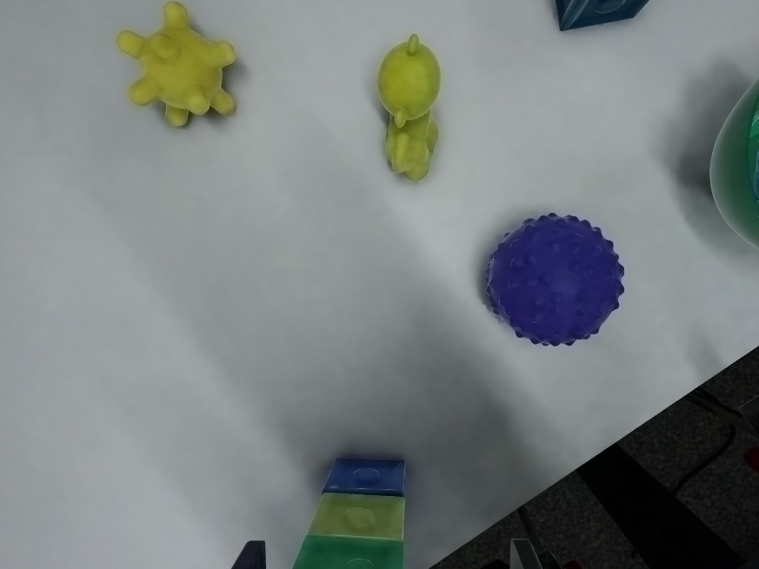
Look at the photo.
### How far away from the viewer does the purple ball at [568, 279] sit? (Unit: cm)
27.4 cm.

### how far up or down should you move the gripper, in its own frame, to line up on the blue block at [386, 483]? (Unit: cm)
4.7 cm down.

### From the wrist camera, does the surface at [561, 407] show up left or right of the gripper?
Right.

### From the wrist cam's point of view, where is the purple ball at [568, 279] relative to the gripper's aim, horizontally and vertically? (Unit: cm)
9.8 cm right, then 9.7 cm up.

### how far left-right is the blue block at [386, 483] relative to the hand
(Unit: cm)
0.8 cm left.

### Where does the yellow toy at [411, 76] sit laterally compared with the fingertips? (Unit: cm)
0.9 cm right.

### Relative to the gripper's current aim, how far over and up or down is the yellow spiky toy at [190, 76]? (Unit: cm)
13.2 cm left, then 22.5 cm up.

